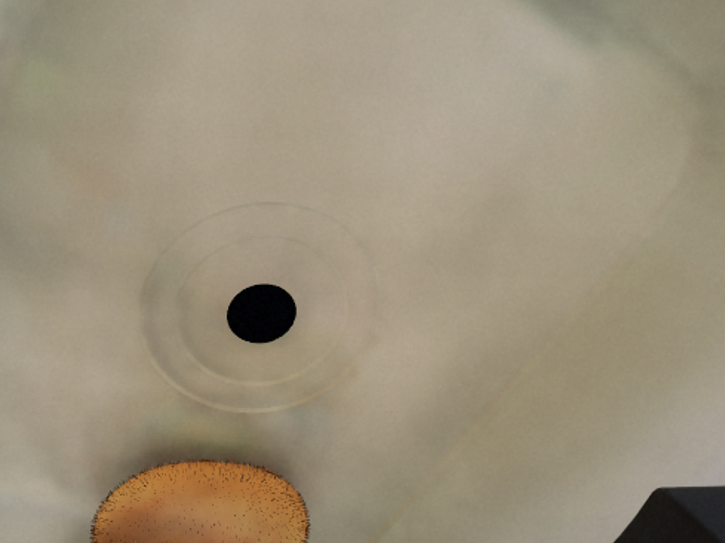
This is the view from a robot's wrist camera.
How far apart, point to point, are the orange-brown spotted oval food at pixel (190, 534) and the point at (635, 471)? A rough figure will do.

10 centimeters

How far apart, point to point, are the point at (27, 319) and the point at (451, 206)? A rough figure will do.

11 centimeters

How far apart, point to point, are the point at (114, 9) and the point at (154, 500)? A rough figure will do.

11 centimeters

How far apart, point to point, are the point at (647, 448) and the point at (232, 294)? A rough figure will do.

10 centimeters

